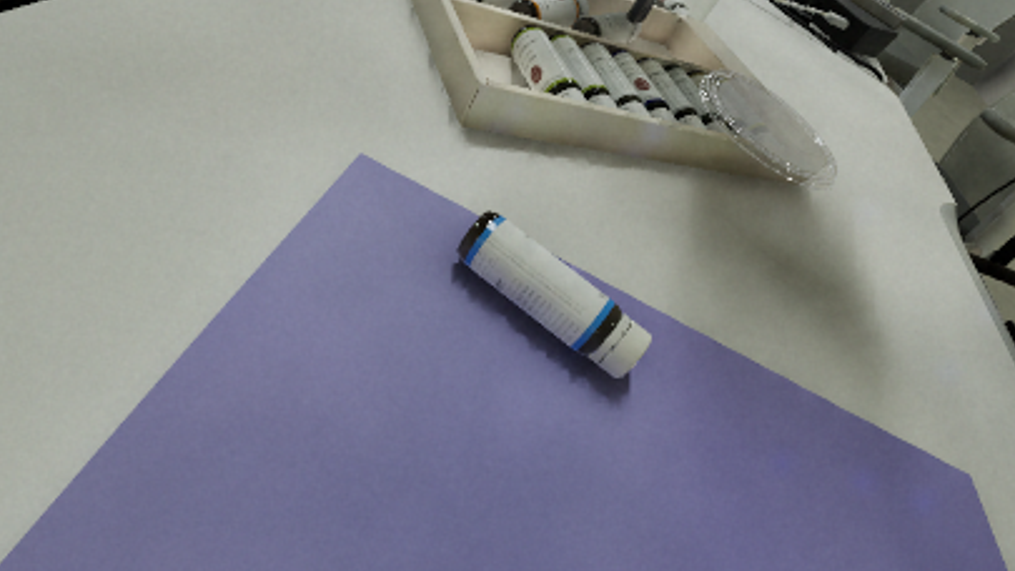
Measure the white bottle @ column 494, row 241 for me, longest side.
6.6 cm
I'm curious how wide the white bottle @ column 494, row 241 is.
2.4 cm
What's the z-distance of the white bottle @ column 494, row 241 from the camera?
20.6 cm
